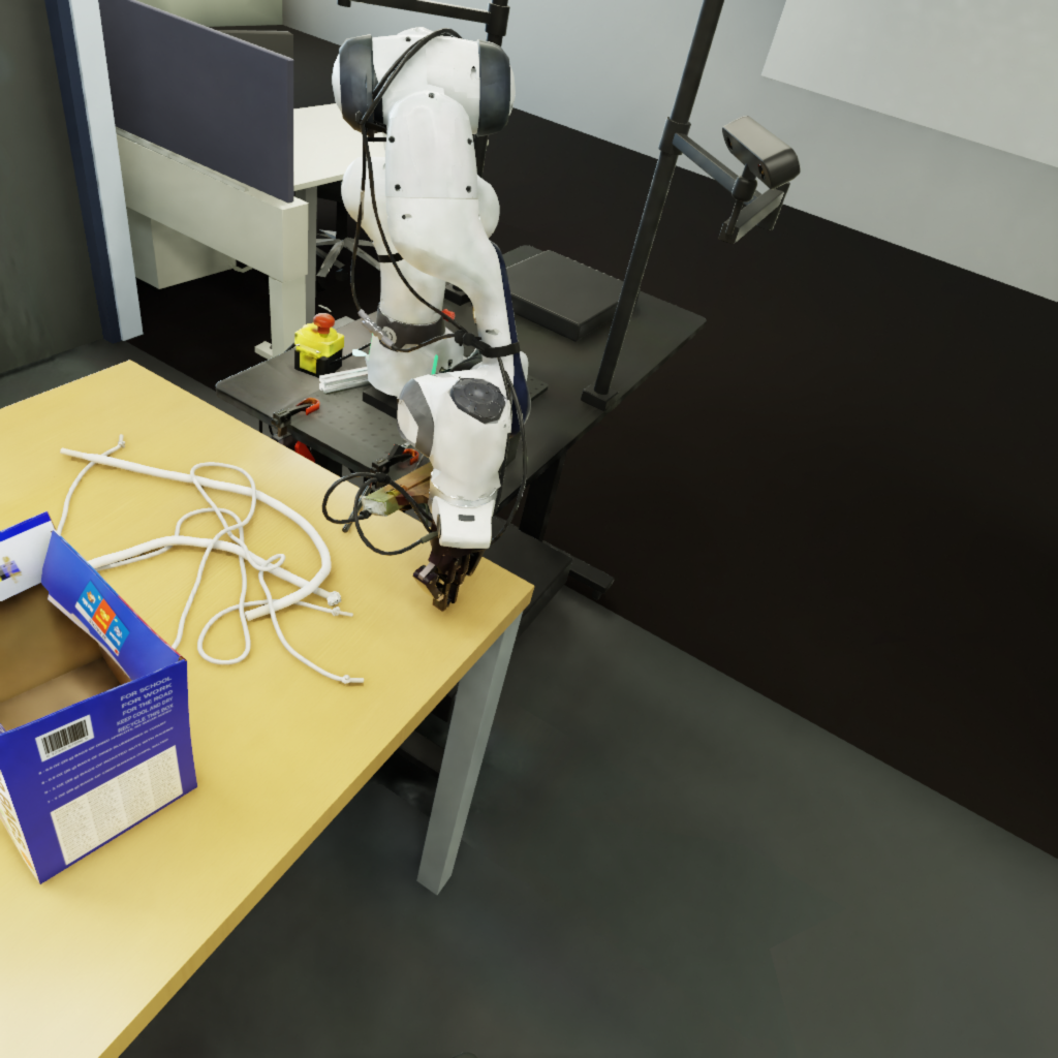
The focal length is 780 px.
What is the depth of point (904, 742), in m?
2.458
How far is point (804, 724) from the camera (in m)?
2.436
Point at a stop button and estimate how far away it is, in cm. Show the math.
Position in the image: (323, 344)
Edge pixels: (296, 345), (344, 345)
Size in the image = 344 - 296 = 48 px
Physical size ≈ 9.2 cm
Distance = focal length × physical size / size in the image = 780 × 9.2 / 48 = 149.5 cm
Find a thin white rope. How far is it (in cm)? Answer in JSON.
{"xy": [228, 529], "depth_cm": 116.9}
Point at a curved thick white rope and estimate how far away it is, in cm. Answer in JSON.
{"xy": [284, 601], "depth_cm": 109.5}
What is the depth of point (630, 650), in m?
2.536
